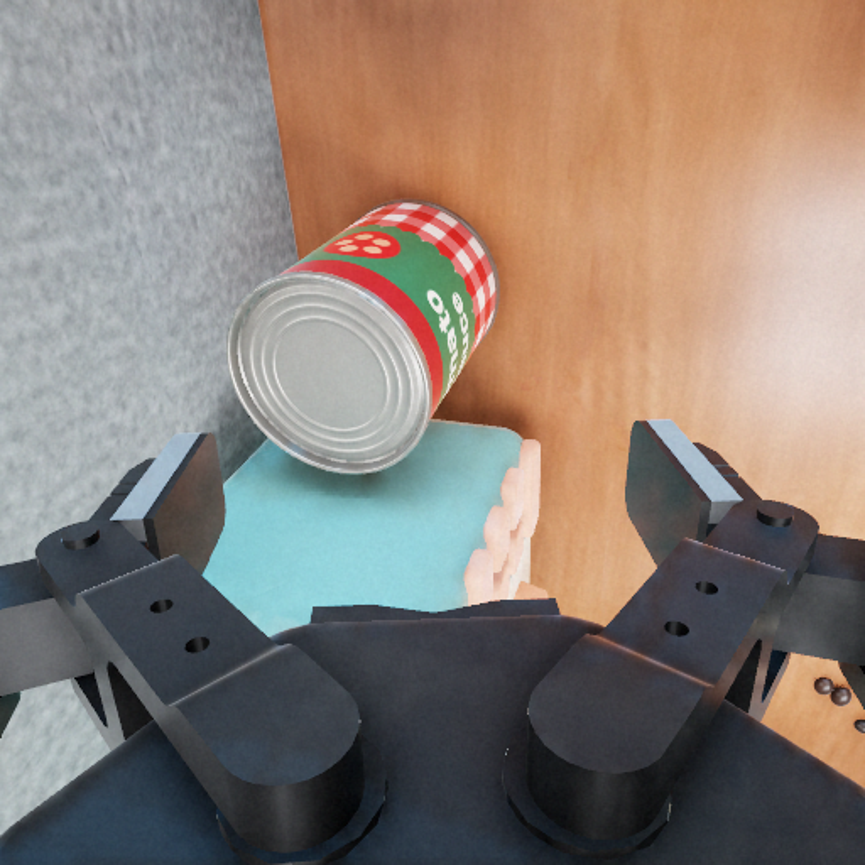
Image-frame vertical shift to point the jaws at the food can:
up
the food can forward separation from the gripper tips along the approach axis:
5 cm
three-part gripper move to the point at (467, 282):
right 2 cm, up 2 cm, forward 10 cm
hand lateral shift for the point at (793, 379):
right 13 cm
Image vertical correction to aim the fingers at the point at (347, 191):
up
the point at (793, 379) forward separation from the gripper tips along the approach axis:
9 cm
